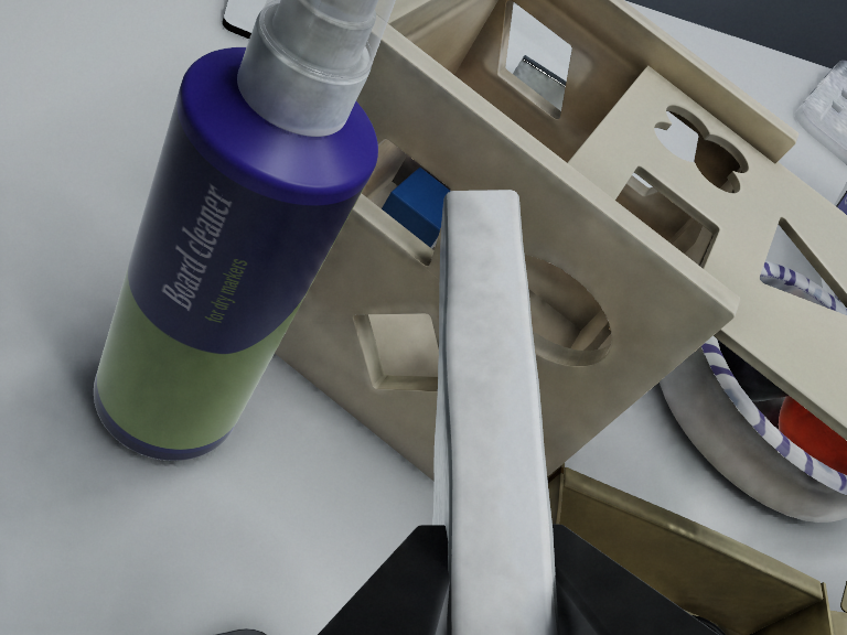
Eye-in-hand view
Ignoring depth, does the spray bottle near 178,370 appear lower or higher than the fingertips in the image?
higher
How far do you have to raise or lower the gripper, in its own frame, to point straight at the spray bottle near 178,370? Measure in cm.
1.9 centimetres down
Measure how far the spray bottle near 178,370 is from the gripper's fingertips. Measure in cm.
15.9 centimetres
